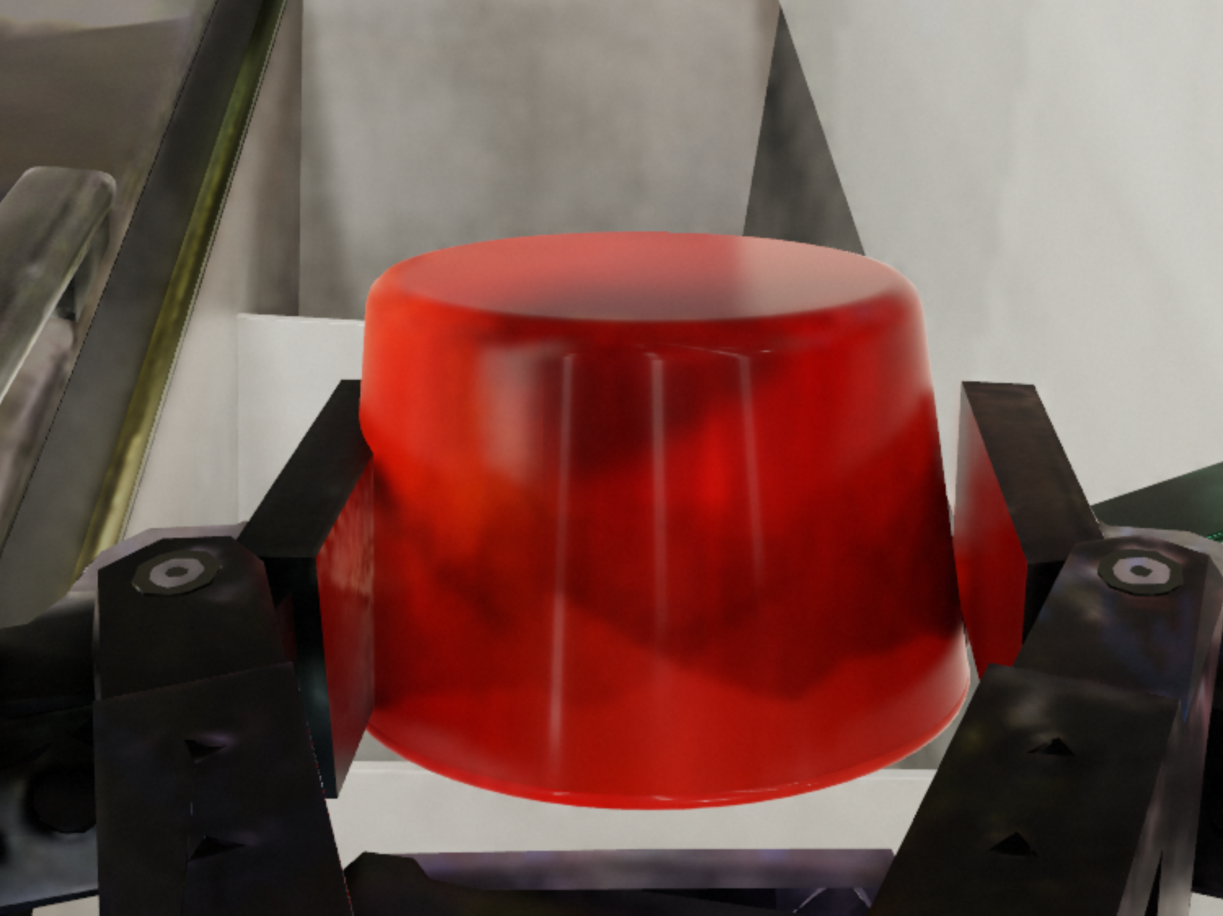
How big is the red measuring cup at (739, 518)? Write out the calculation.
Real size ≈ 5.0 cm
Opposite edges: (373, 526), (948, 514)
Apparent size = √((948 − 373)² + (526 − 514)²) = 575 px
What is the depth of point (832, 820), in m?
0.759
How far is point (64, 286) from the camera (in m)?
0.601
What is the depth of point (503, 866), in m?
0.095
